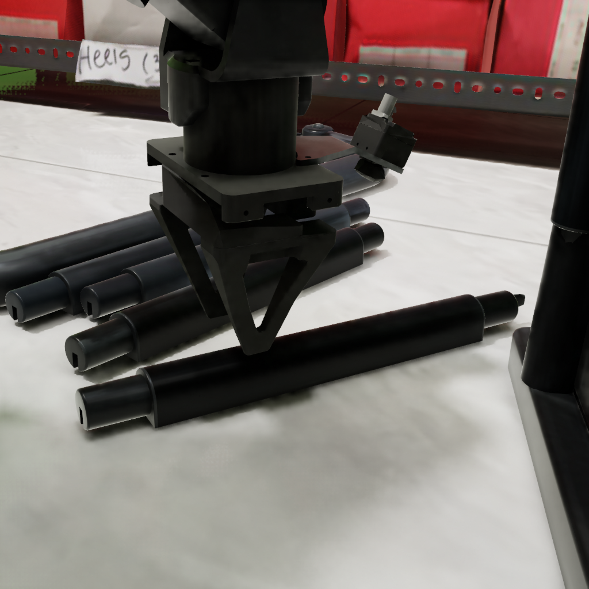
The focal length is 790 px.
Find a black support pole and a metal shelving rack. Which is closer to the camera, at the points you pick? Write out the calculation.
Black support pole: at (243, 373), depth ≈ 42.7 cm
Metal shelving rack: at (483, 103), depth ≈ 91.1 cm
Compare the depths: 42.7 < 91.1
Answer: black support pole
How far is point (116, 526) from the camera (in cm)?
34.2
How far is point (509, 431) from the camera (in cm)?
42.3
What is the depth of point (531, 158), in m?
0.978
